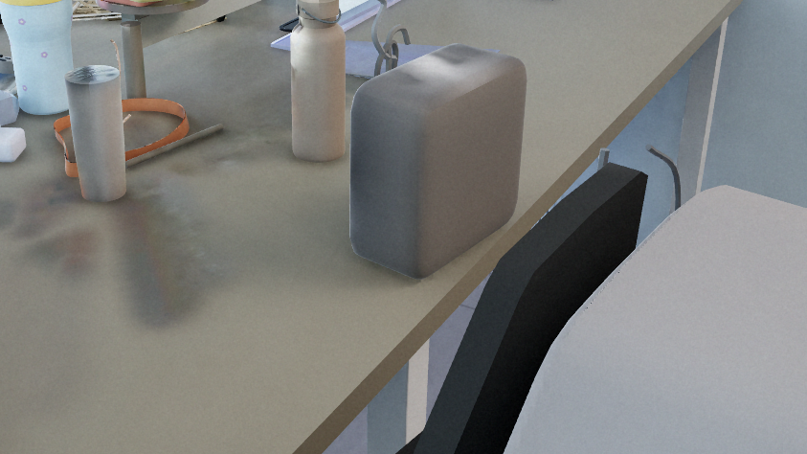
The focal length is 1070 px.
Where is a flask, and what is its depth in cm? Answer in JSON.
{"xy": [313, 137], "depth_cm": 133.2}
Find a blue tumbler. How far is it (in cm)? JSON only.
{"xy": [41, 29], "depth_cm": 143.6}
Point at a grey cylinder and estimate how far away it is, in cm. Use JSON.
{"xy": [84, 91], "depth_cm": 118.9}
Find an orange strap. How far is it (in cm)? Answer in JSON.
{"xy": [145, 105], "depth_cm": 150.7}
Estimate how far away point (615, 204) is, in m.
0.591
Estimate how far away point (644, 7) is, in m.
1.946
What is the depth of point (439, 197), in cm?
104.6
